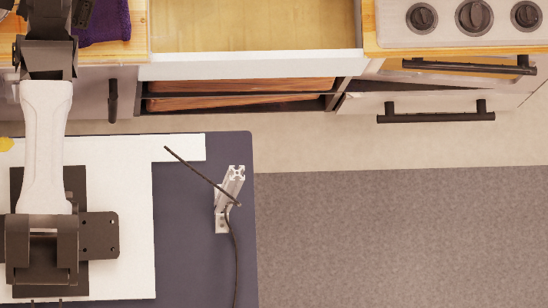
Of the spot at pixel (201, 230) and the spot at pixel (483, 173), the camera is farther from the spot at pixel (483, 173).
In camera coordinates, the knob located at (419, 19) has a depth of 3.13 meters.
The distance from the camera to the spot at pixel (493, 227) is 3.66 meters.
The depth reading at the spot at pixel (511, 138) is 3.69 meters.
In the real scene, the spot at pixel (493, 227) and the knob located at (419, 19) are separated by 0.64 meters, point to point.
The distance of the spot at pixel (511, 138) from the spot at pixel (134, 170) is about 0.86 meters.
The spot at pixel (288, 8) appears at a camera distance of 3.25 meters.
